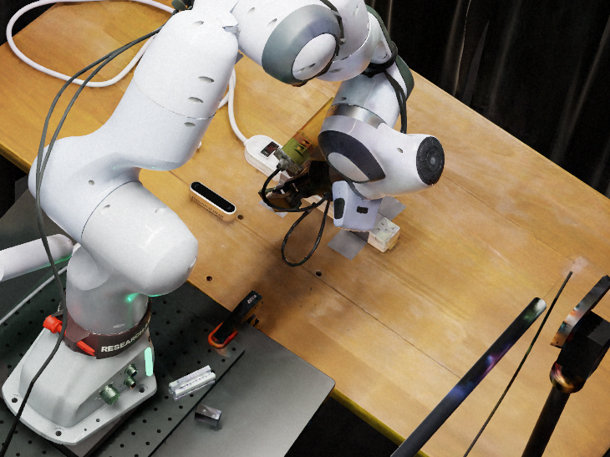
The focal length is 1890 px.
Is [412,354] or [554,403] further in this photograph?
[412,354]

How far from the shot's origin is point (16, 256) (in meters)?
2.509

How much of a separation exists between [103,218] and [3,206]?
0.962 m

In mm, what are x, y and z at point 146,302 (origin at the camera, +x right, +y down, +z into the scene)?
(-213, 99, 2543)

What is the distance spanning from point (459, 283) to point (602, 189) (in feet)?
1.327

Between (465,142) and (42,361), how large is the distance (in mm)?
914

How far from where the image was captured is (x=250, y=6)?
2279 mm

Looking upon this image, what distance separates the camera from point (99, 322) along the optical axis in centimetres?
251.0

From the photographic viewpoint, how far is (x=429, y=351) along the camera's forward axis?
2.896 meters

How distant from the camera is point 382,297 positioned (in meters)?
2.944

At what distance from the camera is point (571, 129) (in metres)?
3.155

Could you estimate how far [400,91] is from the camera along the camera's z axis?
267.3 cm

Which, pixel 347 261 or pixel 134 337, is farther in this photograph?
pixel 347 261

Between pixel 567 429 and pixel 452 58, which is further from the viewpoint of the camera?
pixel 452 58

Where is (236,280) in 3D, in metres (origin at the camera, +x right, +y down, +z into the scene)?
(-0.107, 0.080, 2.929)

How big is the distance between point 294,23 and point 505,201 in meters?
0.923

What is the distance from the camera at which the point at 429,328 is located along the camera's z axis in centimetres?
292.1
